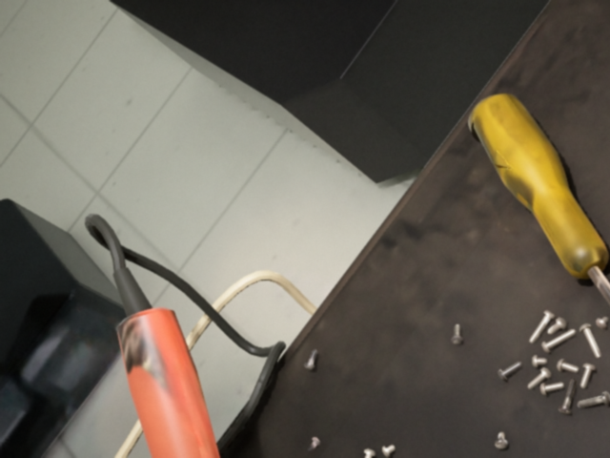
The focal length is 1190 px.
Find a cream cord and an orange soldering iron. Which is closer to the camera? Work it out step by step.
Cream cord: at (227, 294), depth ≈ 63.7 cm
Orange soldering iron: at (163, 372), depth ≈ 48.8 cm
Comparison: 48.8 < 63.7
Answer: orange soldering iron
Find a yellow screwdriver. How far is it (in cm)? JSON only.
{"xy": [498, 134], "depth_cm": 53.4}
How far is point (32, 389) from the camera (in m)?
1.726
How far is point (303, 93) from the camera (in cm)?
141.3
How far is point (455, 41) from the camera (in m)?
1.472
